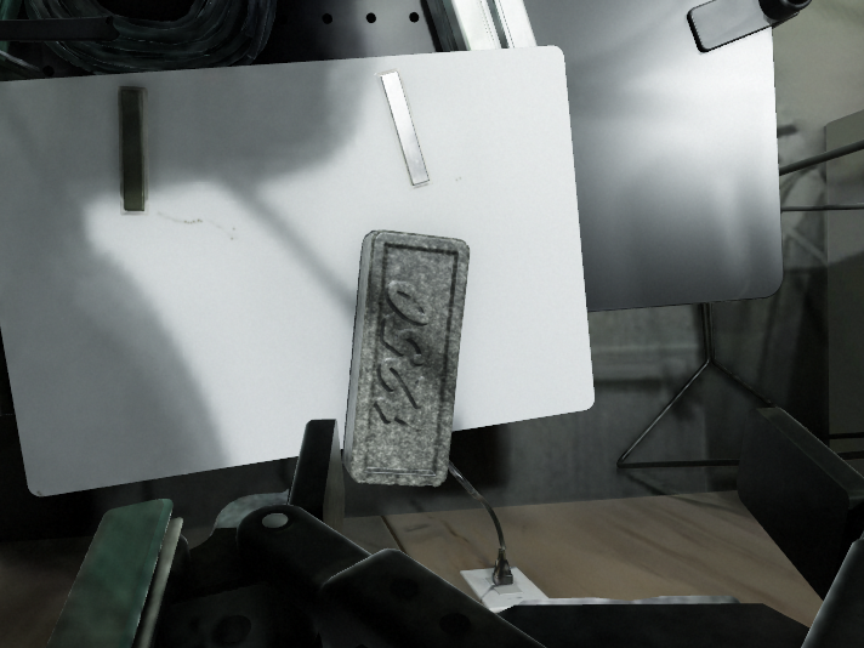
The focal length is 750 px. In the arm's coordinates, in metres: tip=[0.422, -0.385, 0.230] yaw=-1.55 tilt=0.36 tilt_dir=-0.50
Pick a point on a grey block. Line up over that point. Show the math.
Grey block: pixel (426, 299)
Spot straight below the gripper: (388, 369)
Offset right in the picture ≈ 0.020 m
Offset up in the picture ≈ 0.035 m
Picture right, in the arm's axes = (cos(yaw), sin(yaw)) = (cos(-1.55), sin(-1.55)) = (0.021, -1.000)
Picture up, in the arm's axes = (-sin(yaw), cos(yaw)) = (1.000, 0.021)
Move = offset right * picture right + offset up * picture up = 0.020 * (0.021, -1.000) + 0.035 * (1.000, 0.021) = (0.035, -0.019) m
New position = tip + move = (0.422, -0.385) + (0.035, -0.019) = (0.457, -0.404) m
Distance to move = sqrt(0.035^2 + (-0.019)^2) = 0.040 m
Lined up already (within 0.02 m)? 0.040 >= 0.02, so no
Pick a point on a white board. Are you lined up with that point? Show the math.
White board: pixel (180, 251)
Spot straight below the gripper: (388, 369)
Offset right in the picture ≈ -0.100 m
Offset up in the picture ≈ 0.062 m
Picture right, in the arm's axes = (cos(yaw), sin(yaw)) = (cos(-1.55), sin(-1.55)) = (0.021, -1.000)
Picture up, in the arm's axes = (-sin(yaw), cos(yaw)) = (1.000, 0.021)
Move = offset right * picture right + offset up * picture up = -0.100 * (0.021, -1.000) + 0.062 * (1.000, 0.021) = (0.060, 0.101) m
New position = tip + move = (0.422, -0.385) + (0.060, 0.101) = (0.482, -0.284) m
Distance to move = sqrt(0.060^2 + 0.101^2) = 0.117 m
Lined up (within 0.02 m)? 0.117 >= 0.02, so no
